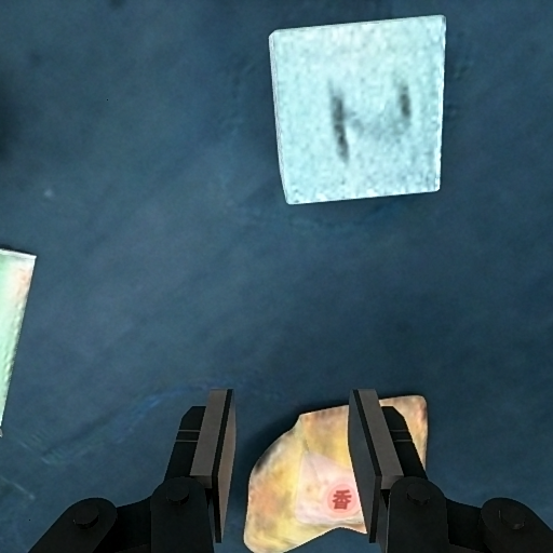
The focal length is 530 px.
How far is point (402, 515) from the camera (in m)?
0.11
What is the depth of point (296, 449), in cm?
35.2
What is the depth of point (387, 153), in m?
0.23
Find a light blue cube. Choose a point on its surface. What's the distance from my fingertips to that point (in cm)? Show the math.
Where the fingertips would meet: at (292, 425), depth ~ 15.7 cm
Light blue cube: at (340, 89), depth ~ 21.6 cm
Forward = object depth - fingertip depth = 21.6 - 15.7 = 5.9 cm
Right of the fingertips ~ 2.1 cm
Down from the fingertips ~ -12.0 cm
Total distance = sqrt(forward**2 + right**2 + down**2) = sqrt(5.9**2 + 2.1**2 + (-12.0)**2) = 13.5 cm
